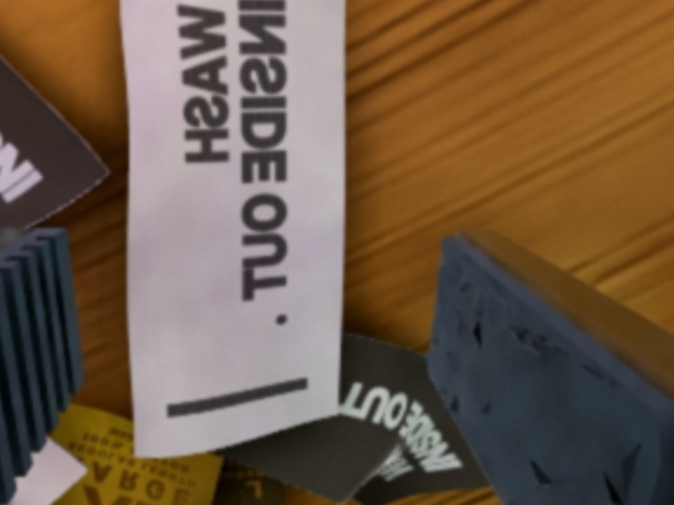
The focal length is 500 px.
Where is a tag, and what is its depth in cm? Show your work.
Position in the image: (226, 125)
Edges: (129, 202), (344, 202)
Size in pixels = 344 - 129 = 215 px
True size: about 3.8 cm
Depth = focal length * true size / size in pixels = 500 * 3.8 / 215 = 8.8 cm
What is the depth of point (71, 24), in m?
0.090
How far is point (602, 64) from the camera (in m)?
0.093
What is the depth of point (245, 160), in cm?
8.7
